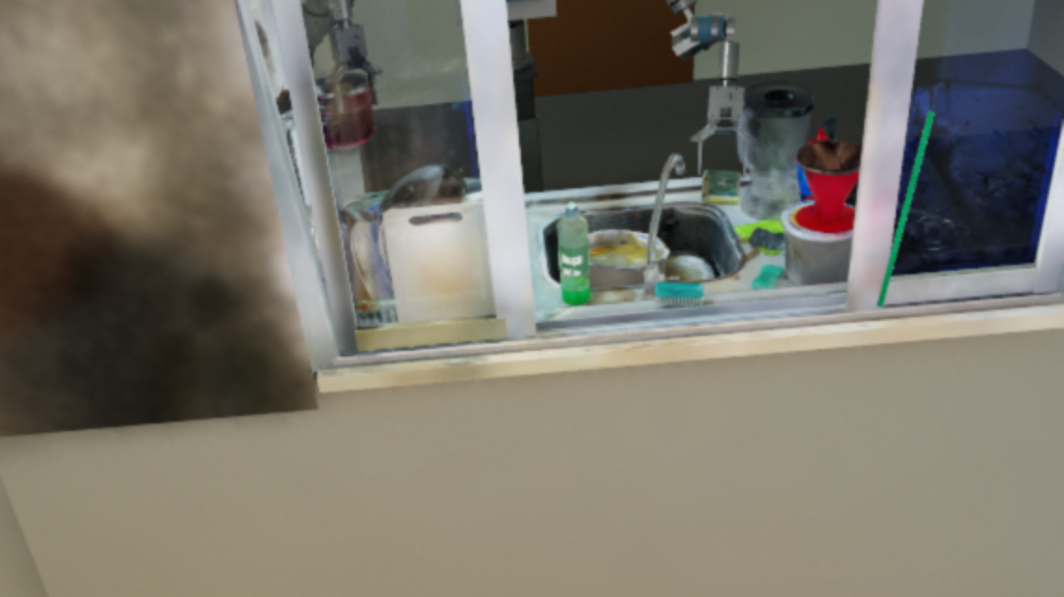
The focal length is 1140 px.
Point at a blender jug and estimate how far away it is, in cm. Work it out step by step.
Location: (779, 148)
Edge pixels: (761, 218), (780, 80)
Size in the image = sqrt((780 - 761)^2 + (218 - 80)^2) = 139 px
True size: about 31.0 cm
Distance from the camera = focal length * true size / size in the image = 1140 * 31.0 / 139 = 254.2 cm
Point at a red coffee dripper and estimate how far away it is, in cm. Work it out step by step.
Location: (826, 202)
Edge pixels: (823, 233), (828, 175)
Size in the image = sqrt((828 - 823)^2 + (233 - 175)^2) = 58 px
True size: about 11.9 cm
Distance from the camera = focal length * true size / size in the image = 1140 * 11.9 / 58 = 233.9 cm
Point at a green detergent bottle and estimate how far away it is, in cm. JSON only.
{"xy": [575, 236], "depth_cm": 225.0}
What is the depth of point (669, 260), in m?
2.67
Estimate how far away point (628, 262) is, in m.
2.54
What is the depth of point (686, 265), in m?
2.64
